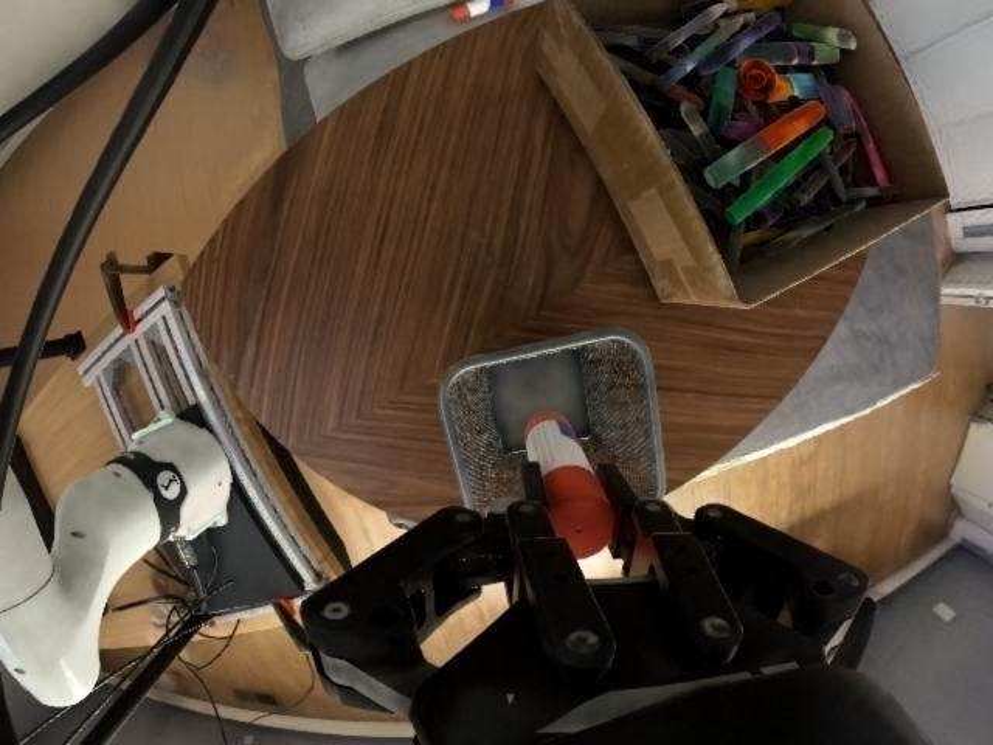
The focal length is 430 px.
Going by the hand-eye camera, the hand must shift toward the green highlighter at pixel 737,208 up.
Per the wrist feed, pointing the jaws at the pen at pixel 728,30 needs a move up.
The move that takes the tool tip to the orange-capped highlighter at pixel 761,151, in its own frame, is 5.0 inches right, 6.5 inches up and 2.5 inches forward.
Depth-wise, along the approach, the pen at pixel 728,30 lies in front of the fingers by 2.6 inches.
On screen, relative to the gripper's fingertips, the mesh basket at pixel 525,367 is higher.
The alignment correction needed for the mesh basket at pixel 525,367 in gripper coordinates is 0.3 inches left and 0.9 inches up.
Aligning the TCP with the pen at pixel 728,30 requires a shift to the right.
